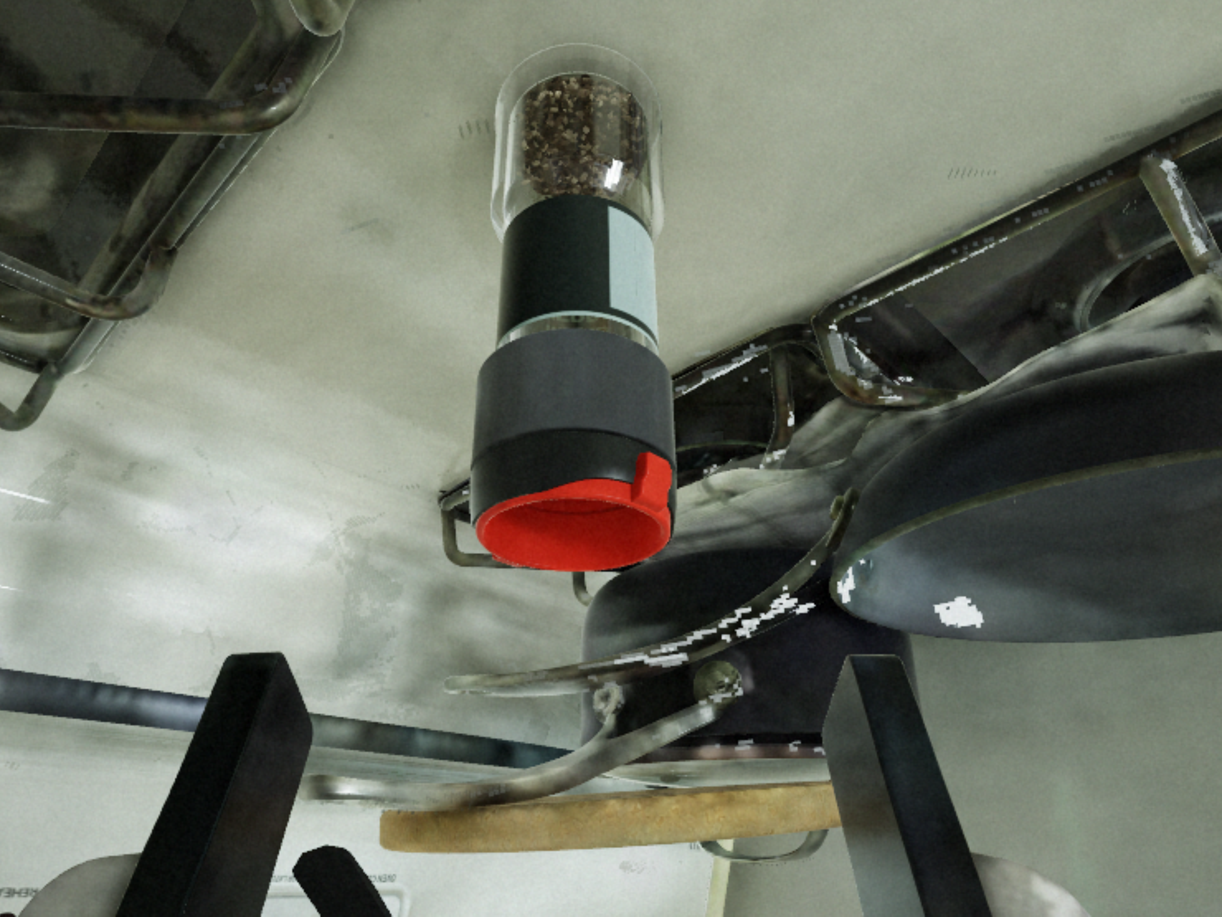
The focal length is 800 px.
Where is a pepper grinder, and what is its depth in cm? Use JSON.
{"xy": [605, 483], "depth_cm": 13.9}
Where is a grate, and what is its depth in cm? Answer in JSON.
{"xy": [705, 372], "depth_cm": 30.8}
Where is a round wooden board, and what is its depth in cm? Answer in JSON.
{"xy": [686, 812], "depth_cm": 21.9}
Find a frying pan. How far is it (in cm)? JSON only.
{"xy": [1130, 475], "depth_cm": 29.7}
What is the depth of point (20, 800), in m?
0.29
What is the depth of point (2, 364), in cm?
31.2
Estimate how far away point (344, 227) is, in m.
0.25
